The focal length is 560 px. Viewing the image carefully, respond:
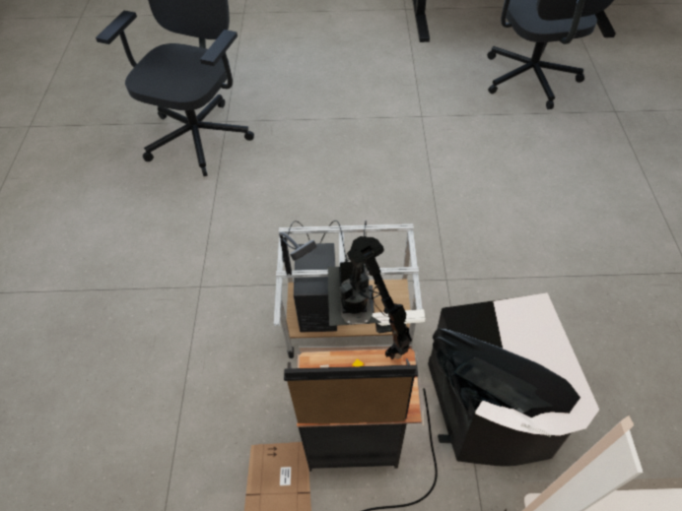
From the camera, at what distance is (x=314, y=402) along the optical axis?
1.653 meters

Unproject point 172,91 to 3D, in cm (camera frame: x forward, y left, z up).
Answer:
(288.8, 86.0, 84.2)

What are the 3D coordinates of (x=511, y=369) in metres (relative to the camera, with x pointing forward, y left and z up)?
(1.909, -0.578, -0.389)

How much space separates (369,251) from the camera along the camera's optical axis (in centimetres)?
171.0

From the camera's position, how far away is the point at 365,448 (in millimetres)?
2018

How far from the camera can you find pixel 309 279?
7.230ft

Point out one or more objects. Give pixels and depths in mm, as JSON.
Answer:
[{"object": "black crumpled fabric", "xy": [495, 379], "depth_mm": 1879}]

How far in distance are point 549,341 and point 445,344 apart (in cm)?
37.5

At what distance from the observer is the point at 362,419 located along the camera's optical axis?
5.831 ft

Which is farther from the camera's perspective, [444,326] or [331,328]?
[331,328]

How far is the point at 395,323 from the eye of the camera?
5.635 feet

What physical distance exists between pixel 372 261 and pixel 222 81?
5.753 feet

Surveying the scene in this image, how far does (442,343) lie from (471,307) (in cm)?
18.8

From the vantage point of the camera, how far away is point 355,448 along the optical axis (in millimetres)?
2016

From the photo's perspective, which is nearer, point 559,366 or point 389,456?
point 559,366

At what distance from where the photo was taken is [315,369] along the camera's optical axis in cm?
148.3

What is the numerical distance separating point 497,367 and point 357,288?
0.544 meters

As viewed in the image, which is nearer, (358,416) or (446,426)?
(358,416)
